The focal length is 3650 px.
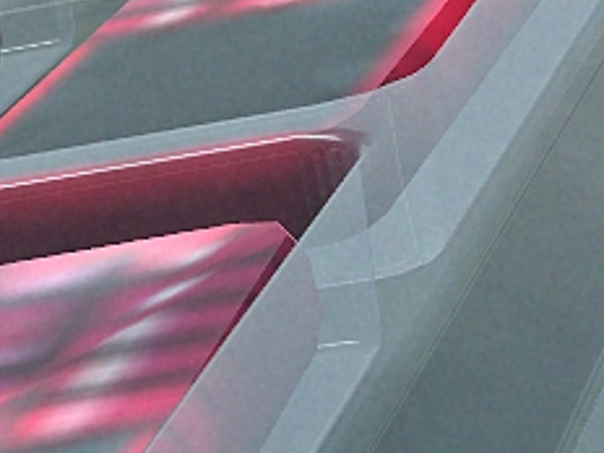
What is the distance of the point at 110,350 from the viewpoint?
0.313 m

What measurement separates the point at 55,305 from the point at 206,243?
0.053 ft

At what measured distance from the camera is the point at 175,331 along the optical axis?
1.029 feet

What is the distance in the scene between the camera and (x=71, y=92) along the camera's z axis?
1.349 ft

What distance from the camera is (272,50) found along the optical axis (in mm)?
406

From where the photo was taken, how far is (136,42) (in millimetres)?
427

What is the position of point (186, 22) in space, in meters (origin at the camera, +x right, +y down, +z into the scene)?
(-0.014, -0.024, 0.431)

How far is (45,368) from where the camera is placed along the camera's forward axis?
0.313 m

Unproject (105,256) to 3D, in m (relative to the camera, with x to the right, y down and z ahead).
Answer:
(-0.018, 0.003, 0.342)

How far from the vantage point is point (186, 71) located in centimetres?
40.7

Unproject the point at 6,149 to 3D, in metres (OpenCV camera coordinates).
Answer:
(-0.032, -0.008, 0.393)

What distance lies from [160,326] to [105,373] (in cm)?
1.0

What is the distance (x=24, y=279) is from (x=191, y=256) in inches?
0.68

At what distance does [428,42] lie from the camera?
396mm

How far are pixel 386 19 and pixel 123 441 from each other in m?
0.126

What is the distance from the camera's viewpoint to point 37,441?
0.295 metres
